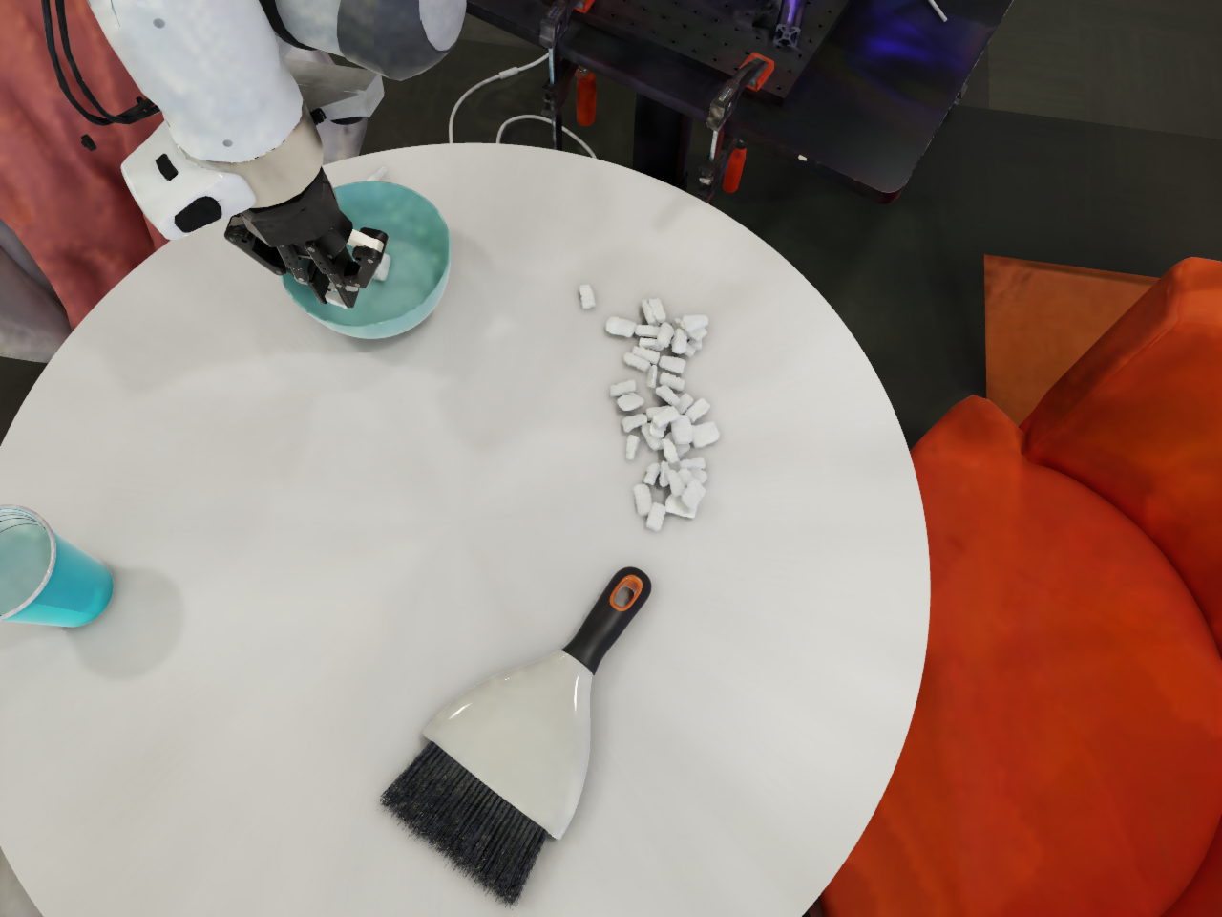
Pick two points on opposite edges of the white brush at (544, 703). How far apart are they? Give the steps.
True size ≈ 28.8 cm
Edges: (444, 857), (634, 567)
Size in pixels = √((634 - 444)² + (857 - 567)²) = 347 px
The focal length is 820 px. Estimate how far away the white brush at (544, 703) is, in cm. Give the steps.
Distance from the camera = focal length · true size / size in pixels = 820 · 28.8 / 347 = 68.1 cm
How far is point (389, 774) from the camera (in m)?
0.710
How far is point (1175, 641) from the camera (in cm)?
107.2
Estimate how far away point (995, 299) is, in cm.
176.2
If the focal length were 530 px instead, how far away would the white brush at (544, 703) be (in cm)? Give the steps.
Distance from the camera = focal length · true size / size in pixels = 530 · 28.8 / 347 = 44.0 cm
